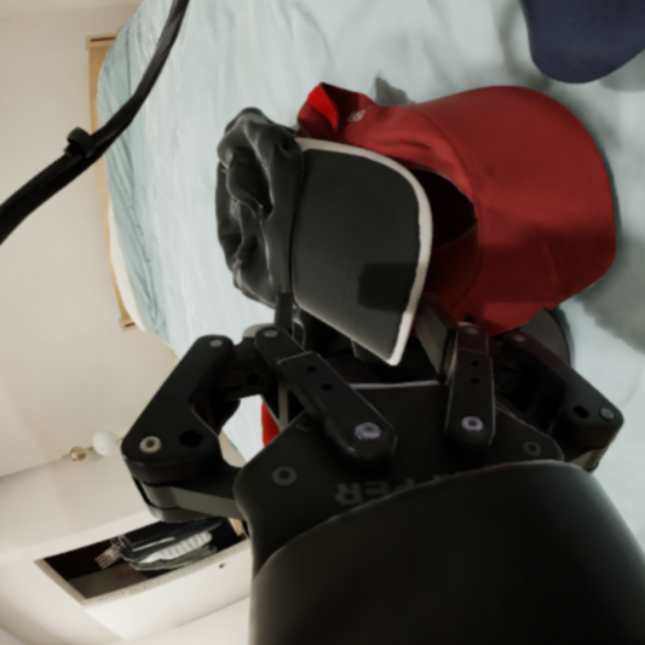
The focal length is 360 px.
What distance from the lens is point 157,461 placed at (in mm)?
69

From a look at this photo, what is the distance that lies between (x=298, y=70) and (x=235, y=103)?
165 millimetres

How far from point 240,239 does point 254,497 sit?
0.919 ft

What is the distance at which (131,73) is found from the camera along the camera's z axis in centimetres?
93.7

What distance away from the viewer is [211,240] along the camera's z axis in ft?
2.02

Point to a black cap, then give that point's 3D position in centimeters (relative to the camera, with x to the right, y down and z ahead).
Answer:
(340, 222), at (1.0, -5.2, 18.0)

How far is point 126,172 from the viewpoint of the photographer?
1073 millimetres

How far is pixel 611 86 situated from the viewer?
107 millimetres

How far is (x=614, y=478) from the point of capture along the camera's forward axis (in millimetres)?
150

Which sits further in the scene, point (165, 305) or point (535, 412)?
point (165, 305)

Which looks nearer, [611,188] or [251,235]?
[611,188]

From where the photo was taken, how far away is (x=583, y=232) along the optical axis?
5.62 inches

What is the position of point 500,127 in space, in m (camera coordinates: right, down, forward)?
(0.095, -0.101, 0.152)

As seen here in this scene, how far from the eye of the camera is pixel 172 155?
726mm

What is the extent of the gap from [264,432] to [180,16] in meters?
0.28

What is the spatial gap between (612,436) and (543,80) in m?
0.19

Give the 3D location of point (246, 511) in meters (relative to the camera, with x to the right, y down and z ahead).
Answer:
(-0.015, 0.039, 0.065)

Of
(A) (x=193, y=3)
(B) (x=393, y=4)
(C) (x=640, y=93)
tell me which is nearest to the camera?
(C) (x=640, y=93)
